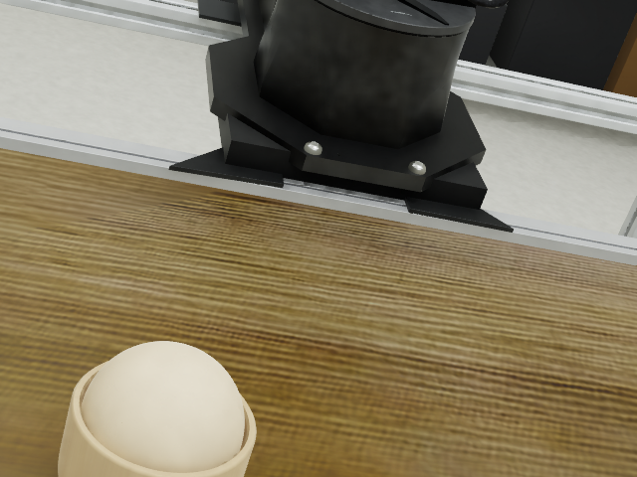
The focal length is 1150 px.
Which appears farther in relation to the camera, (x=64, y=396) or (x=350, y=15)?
(x=350, y=15)

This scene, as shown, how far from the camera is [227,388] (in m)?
0.29

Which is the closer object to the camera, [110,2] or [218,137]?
[110,2]

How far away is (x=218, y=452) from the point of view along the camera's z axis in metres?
0.28

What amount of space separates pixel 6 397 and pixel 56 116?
182.1 cm

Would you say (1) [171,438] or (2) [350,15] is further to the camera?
(2) [350,15]

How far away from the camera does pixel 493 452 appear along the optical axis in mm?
417

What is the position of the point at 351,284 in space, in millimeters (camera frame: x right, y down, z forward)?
(14, 20, 490)

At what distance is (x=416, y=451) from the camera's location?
406 millimetres

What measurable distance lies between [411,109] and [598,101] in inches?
10.04

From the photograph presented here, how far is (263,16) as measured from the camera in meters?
0.70

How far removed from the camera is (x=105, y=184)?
0.50 m

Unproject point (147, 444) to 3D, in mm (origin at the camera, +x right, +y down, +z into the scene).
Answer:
(-41, 49, 274)

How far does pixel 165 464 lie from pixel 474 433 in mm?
176

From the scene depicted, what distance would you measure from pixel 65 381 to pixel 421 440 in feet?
0.41

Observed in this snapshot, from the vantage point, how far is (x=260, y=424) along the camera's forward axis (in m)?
0.39

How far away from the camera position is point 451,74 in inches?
24.07

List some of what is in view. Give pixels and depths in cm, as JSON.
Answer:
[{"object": "cream ovoid", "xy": [174, 413], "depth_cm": 27.6}]
